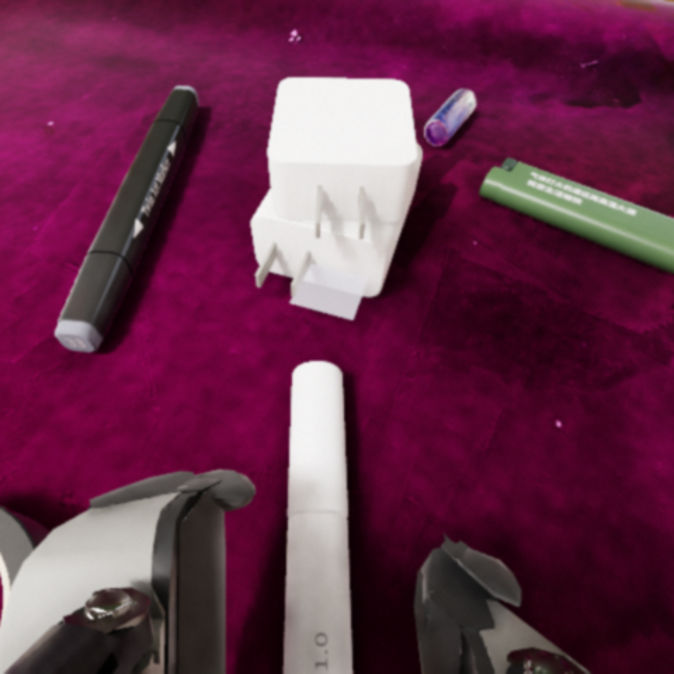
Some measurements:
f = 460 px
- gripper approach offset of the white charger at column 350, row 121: 3.7 cm
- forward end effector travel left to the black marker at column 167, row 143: 9.1 cm
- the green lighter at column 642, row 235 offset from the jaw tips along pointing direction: 6.5 cm
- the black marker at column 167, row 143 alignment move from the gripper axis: 6.6 cm to the left, 13.9 cm up
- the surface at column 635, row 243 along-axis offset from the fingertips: 6.6 cm
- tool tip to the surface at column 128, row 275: 12.1 cm
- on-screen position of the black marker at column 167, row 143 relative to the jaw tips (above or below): above
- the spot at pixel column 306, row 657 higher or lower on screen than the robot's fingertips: lower
